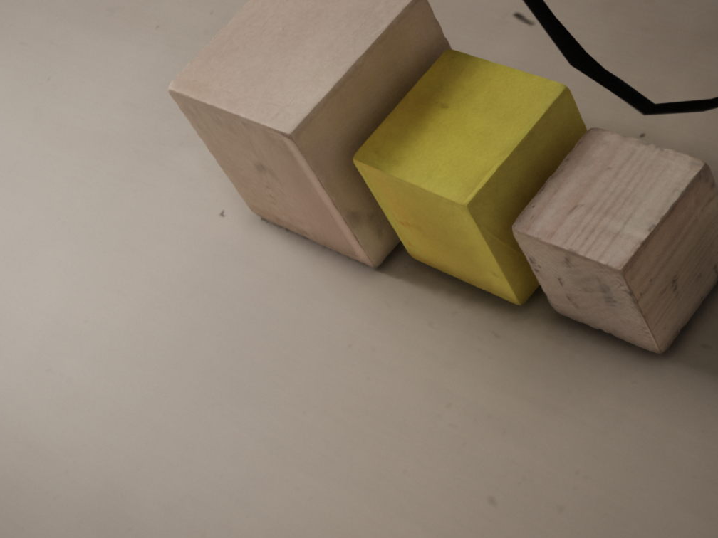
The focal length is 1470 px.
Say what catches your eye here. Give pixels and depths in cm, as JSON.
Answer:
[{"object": "striped grain wooden cube", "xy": [649, 213], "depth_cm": 48.4}]

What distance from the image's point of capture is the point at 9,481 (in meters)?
0.605

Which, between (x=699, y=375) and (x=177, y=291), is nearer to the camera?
(x=699, y=375)

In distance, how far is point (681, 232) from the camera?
491 millimetres

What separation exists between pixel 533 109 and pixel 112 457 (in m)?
0.219

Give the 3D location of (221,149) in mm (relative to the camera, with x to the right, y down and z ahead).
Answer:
(-56, -49, 603)

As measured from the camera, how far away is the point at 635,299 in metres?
0.486

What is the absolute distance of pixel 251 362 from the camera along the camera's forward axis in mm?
590

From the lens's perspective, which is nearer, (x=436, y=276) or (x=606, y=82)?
(x=606, y=82)

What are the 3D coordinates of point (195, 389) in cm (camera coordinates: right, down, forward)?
(-6.6, 4.9, 59.3)

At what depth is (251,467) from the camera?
555mm

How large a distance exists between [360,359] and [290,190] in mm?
74

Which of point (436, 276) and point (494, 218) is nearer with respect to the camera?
point (494, 218)

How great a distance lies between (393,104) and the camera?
0.570 m

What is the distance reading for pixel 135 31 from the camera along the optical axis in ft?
2.559

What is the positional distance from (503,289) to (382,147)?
69mm

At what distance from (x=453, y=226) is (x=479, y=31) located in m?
0.161

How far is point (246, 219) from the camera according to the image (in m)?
0.646
